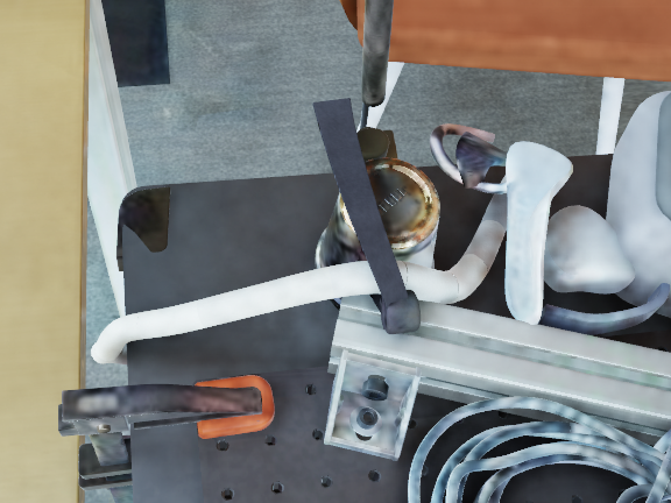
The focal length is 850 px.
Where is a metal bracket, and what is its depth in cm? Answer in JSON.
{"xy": [357, 403], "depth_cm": 45.0}
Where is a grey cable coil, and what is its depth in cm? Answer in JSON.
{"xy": [662, 470], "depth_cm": 41.1}
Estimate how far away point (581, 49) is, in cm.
115.2
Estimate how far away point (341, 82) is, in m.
1.690
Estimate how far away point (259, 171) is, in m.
1.574
